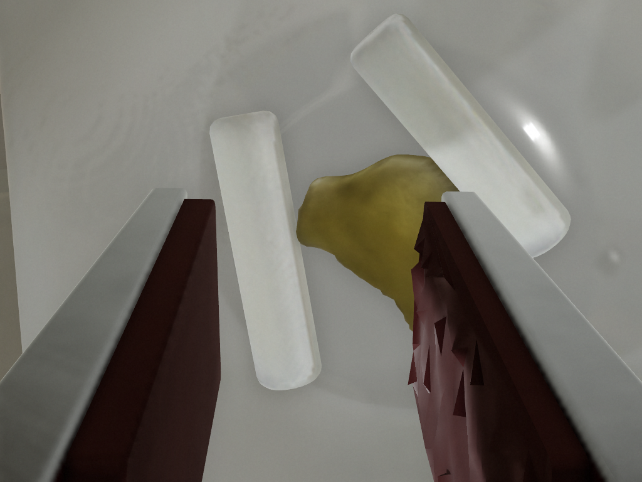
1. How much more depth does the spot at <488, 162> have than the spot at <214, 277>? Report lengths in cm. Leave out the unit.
2.6
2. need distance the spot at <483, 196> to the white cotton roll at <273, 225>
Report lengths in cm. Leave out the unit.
2.9
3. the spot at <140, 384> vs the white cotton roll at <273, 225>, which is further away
white cotton roll at <273, 225>
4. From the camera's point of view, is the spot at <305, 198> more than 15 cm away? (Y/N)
N.
